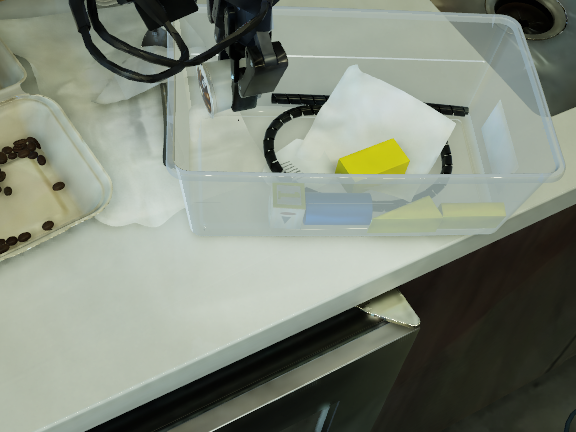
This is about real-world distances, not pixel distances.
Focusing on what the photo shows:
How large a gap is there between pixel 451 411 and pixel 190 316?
0.82 metres

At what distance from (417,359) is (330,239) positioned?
372 mm

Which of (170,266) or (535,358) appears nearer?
(170,266)

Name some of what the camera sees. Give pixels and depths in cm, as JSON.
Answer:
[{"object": "small cup", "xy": [219, 90], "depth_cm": 71.9}, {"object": "beige container", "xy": [33, 197], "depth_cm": 78.3}]

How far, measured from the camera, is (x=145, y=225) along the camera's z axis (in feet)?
2.56

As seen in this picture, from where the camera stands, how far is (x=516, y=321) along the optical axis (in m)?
1.21

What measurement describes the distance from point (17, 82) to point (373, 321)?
0.40 m

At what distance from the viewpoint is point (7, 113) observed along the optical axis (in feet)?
2.63

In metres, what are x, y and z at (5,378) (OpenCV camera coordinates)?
(-0.221, 0.127, 0.684)

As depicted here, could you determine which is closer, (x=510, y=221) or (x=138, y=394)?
(x=138, y=394)

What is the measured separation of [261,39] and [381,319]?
0.976ft

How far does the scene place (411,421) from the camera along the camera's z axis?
4.424ft

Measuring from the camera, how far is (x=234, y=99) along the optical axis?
725 mm

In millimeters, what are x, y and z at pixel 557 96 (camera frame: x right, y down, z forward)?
(363, -161, 1175)

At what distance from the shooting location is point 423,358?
111.6cm

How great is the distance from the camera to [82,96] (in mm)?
856

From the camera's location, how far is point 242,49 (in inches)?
26.80

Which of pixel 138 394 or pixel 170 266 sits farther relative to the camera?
pixel 170 266
